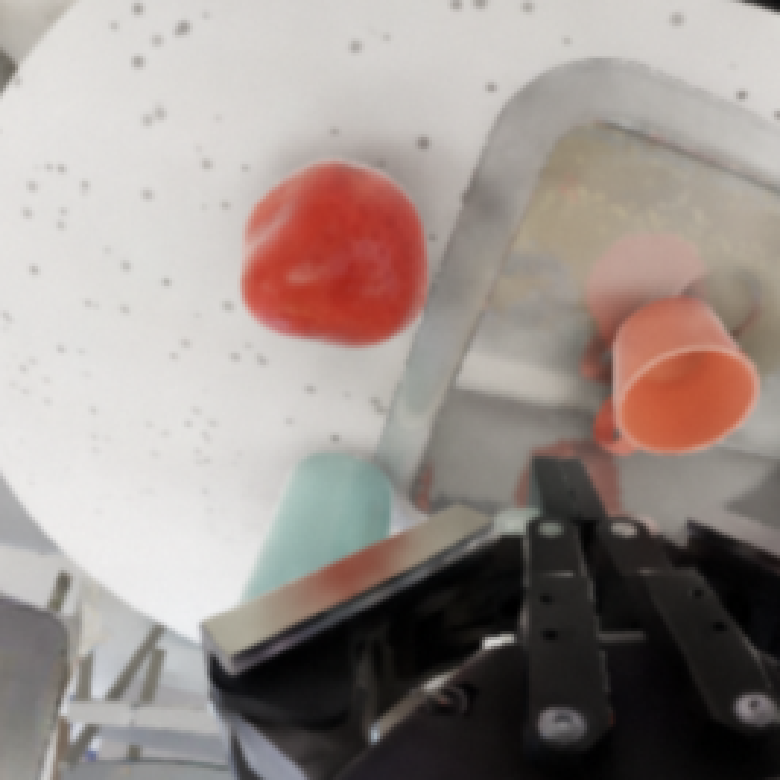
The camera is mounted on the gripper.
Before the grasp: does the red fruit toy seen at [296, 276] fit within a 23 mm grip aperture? No.
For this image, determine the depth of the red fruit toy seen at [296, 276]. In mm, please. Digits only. 128
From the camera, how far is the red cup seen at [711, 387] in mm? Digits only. 264
